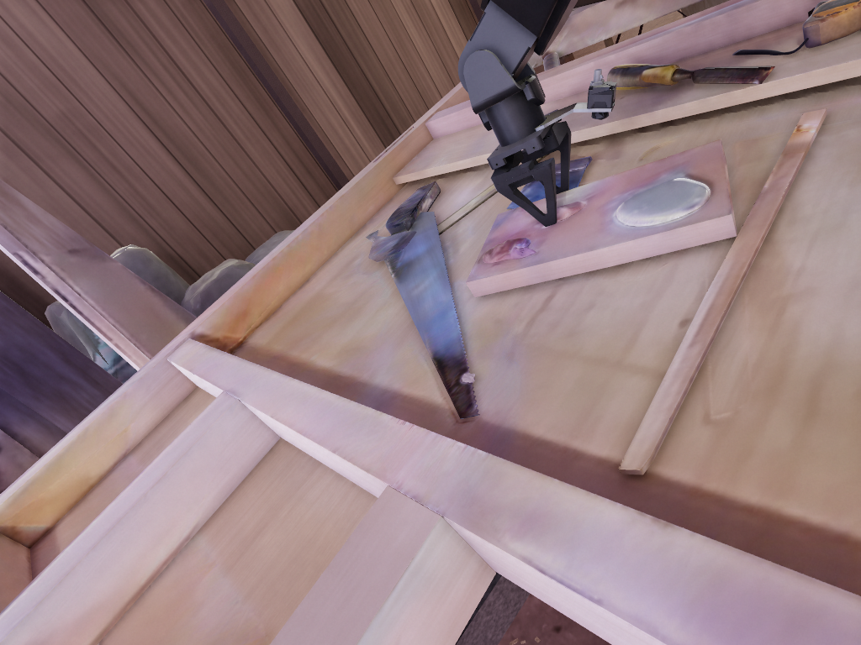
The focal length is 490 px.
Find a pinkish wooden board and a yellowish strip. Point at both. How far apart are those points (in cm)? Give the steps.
Pinkish wooden board: pixel (623, 219), depth ≈ 49.5 cm
Yellowish strip: pixel (485, 196), depth ≈ 80.9 cm
Difference in the image plane ≈ 14.7 cm
Depth difference = 80.9 - 49.5 = 31.4 cm
Distance = √(difference in the image plane² + depth difference²) = √(14.7² + 31.4²) = 34.7 cm
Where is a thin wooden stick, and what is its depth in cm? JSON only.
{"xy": [660, 412], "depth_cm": 34.1}
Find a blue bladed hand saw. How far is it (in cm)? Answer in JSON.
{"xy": [424, 268], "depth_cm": 71.4}
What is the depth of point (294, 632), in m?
0.282
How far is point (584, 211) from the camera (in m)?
0.555
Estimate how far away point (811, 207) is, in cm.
41.6
